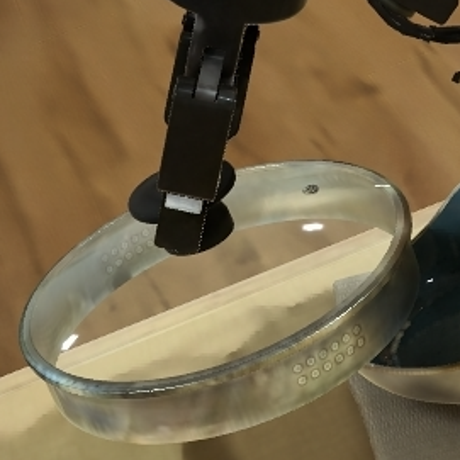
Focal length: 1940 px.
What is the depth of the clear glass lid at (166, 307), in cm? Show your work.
Actual size ≈ 20.1 cm
Endpoints: (18, 334), (417, 263)
Apparent size = √((417 - 18)² + (334 - 263)²) = 405 px
Distance from the camera = focal length · actual size / apparent size = 1940 · 20.1 / 405 = 96.3 cm
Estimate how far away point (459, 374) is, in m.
0.934
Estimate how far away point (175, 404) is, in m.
0.893
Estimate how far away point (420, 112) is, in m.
2.809
